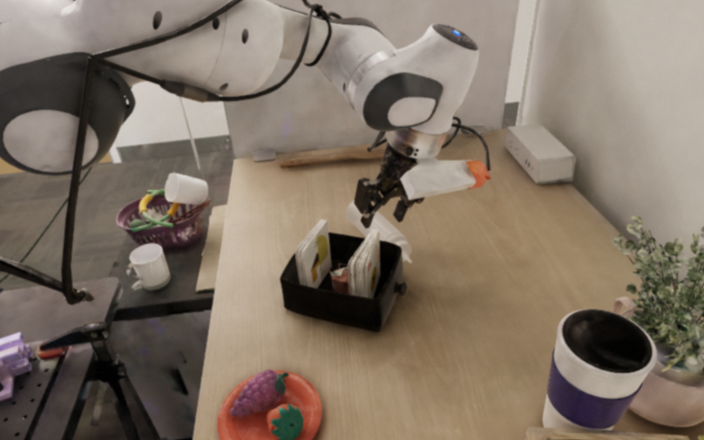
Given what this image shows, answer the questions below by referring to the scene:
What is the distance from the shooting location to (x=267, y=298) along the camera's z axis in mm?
803

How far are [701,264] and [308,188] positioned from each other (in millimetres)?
729

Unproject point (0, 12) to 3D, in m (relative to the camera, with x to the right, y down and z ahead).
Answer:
(-0.305, -0.180, 0.403)

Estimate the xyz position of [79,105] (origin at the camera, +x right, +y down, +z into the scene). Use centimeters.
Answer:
(-22.1, -9.3, 38.0)

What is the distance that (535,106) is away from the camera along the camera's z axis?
4.010 ft

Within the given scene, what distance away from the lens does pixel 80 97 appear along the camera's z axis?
37.9 cm

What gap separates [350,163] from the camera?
117.4 centimetres

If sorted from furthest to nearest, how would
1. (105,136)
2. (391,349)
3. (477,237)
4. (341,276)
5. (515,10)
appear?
1. (515,10)
2. (477,237)
3. (341,276)
4. (391,349)
5. (105,136)

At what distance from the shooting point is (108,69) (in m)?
0.395

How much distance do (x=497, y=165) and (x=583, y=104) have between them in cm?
21.1

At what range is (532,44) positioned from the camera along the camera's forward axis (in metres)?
1.198

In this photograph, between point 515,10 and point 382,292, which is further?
point 515,10

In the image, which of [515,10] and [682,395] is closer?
[682,395]

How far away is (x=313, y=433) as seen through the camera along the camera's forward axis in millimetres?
592

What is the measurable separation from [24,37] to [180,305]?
759mm

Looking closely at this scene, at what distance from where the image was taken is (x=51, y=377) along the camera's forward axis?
0.681m

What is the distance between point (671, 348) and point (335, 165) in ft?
2.540
